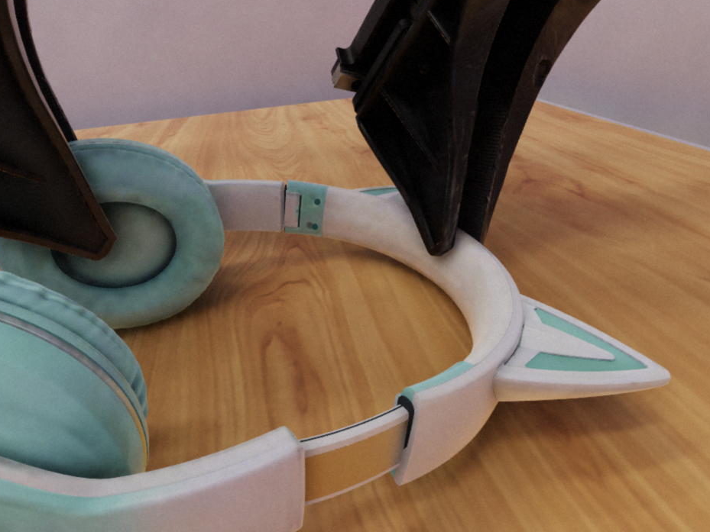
Find the depth of pixel x=309, y=507. Measure in cm. Reply in plain English.
The distance between the lens and pixel x=309, y=507 is 12.8cm.
Which object has the greater depth, pixel x=659, y=188 or pixel x=225, y=136? Reply in plain English.
Ranking pixel x=659, y=188 and pixel x=225, y=136 by depth, the farther comes out as pixel x=225, y=136.
Is it pixel x=400, y=308 or pixel x=242, y=382 that's farther from the camera? Reply in plain English.
Comparing how far pixel x=400, y=308 and pixel x=242, y=382 are from the camera, the farther is pixel x=400, y=308.
depth check: pixel x=537, y=201 vs pixel x=623, y=258, which is farther
Reply in plain English.
Between pixel x=537, y=201 and pixel x=623, y=258, the object deeper in the scene is pixel x=537, y=201.
Find the distance between pixel x=309, y=507 and pixel x=537, y=201. Measure in cm. Reply in plain English.
Pixel x=309, y=507 and pixel x=537, y=201 sit about 24.6cm from each other.
